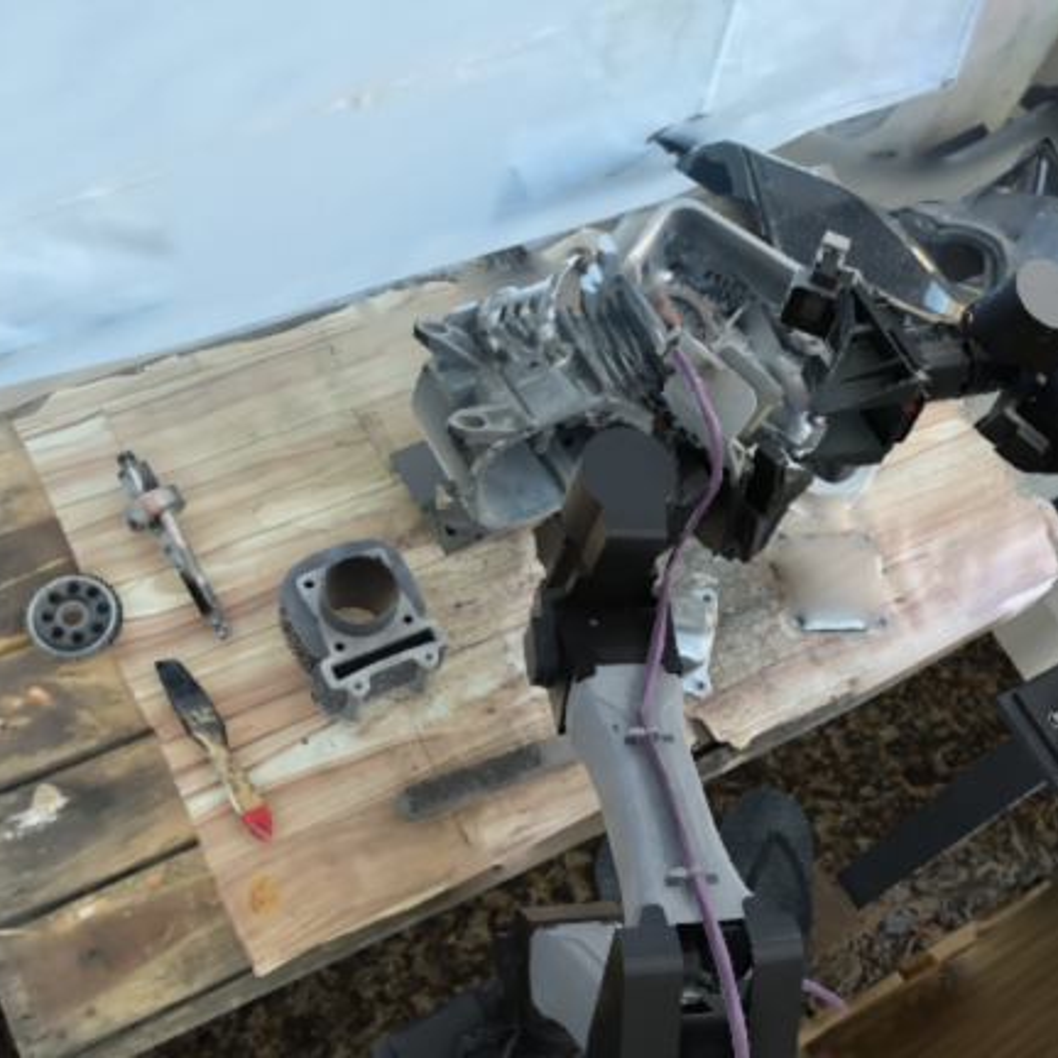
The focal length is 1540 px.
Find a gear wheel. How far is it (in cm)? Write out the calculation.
Pixel: (42, 606)
Opposite edges: (27, 629), (122, 605)
Size in the image = sqrt((122 - 27)^2 + (629 - 605)^2) = 98 px
True size ≈ 7.1 cm
Depth = focal length * true size / size in the image = 1540 * 7.1 / 98 = 111.6 cm
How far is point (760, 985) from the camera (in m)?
0.737
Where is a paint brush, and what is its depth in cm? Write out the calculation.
Pixel: (189, 709)
Opposite edges: (164, 659), (271, 838)
Size in the image = sqrt((271 - 164)^2 + (838 - 659)^2) = 209 px
True size ≈ 16.3 cm
Depth = focal length * true size / size in the image = 1540 * 16.3 / 209 = 120.1 cm
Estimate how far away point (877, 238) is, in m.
1.522
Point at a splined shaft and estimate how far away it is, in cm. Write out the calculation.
Pixel: (160, 520)
Opposite edges: (125, 450), (220, 641)
Size in the image = sqrt((220 - 125)^2 + (641 - 450)^2) = 213 px
True size ≈ 17.1 cm
Depth = focal length * true size / size in the image = 1540 * 17.1 / 213 = 123.6 cm
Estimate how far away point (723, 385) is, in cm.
90.6
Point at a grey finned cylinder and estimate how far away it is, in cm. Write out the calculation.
Pixel: (336, 571)
Opposite edges: (324, 548), (391, 695)
Size in the image = sqrt((391 - 324)^2 + (695 - 548)^2) = 162 px
True size ≈ 12.6 cm
Depth = focal length * true size / size in the image = 1540 * 12.6 / 162 = 119.8 cm
